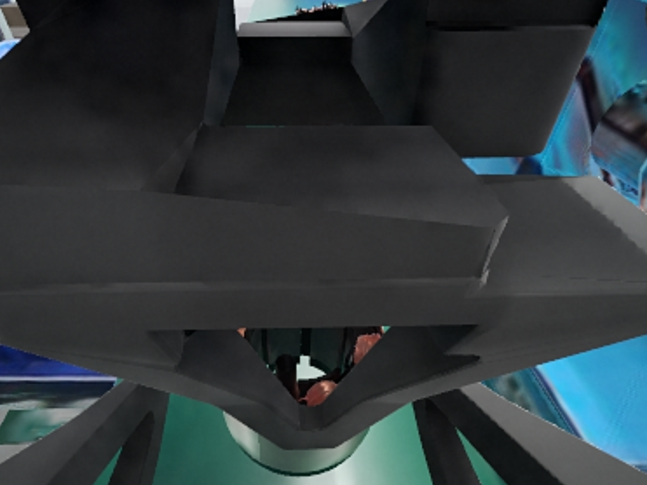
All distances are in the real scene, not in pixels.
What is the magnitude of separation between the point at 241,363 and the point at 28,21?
0.051m

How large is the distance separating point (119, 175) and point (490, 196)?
0.028 m

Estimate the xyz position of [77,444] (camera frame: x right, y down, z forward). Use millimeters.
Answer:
(-45, 36, 64)

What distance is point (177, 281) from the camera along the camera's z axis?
0.030 m

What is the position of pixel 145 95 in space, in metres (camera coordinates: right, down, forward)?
(-0.019, -0.015, 0.040)

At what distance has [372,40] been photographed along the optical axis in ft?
0.228

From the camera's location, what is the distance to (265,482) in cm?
16.7

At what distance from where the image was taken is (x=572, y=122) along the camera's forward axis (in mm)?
187

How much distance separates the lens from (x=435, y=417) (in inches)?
4.02

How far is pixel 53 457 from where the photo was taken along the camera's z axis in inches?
2.37

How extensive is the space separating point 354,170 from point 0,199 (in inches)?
1.07

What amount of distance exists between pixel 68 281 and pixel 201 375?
0.025m

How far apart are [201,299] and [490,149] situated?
40 millimetres

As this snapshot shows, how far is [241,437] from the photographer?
104 millimetres

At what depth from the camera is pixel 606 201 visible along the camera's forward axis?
0.046 m

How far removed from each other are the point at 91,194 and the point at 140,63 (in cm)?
2.5

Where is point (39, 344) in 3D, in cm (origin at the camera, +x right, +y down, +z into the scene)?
(-2.7, 1.0, 3.3)

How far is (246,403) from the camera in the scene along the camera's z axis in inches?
2.58
